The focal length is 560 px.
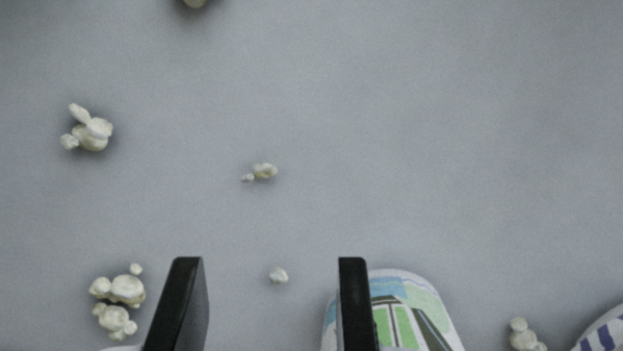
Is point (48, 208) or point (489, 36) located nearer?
point (489, 36)

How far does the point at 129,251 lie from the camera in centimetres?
26.5

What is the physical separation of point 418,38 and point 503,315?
15.6 cm

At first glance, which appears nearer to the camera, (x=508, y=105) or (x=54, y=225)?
(x=508, y=105)

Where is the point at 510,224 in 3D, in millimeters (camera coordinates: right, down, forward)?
(92, 23, 258)

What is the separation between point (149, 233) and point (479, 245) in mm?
156

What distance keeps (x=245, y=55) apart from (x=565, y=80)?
0.128m

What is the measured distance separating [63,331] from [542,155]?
25.2 cm

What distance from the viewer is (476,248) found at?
26.5 cm

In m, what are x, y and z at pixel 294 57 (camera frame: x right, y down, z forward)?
(-0.007, -0.046, 0.217)

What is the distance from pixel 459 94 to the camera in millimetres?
225

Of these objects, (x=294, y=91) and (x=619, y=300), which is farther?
(x=619, y=300)

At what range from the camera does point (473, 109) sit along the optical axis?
0.750 ft

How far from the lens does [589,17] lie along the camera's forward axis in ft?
0.687

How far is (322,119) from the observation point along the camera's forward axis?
23.1 centimetres

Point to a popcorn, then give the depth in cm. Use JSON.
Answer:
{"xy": [528, 342], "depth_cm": 28.4}

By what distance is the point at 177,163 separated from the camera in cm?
24.1

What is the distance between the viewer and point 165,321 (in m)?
0.116
